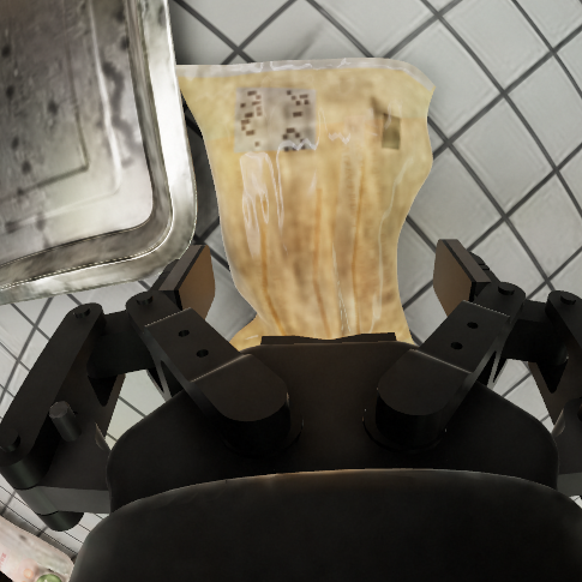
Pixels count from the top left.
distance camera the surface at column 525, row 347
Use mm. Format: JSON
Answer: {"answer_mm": 98}
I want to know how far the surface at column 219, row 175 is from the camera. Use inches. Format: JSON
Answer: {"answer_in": 5.8}
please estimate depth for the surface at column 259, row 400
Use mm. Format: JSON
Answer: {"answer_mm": 61}
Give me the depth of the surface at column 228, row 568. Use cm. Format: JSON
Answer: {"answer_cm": 2.2}
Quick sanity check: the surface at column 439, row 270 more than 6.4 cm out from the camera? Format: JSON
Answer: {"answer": true}
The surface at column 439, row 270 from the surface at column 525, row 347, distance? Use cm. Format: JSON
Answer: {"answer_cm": 4.8}
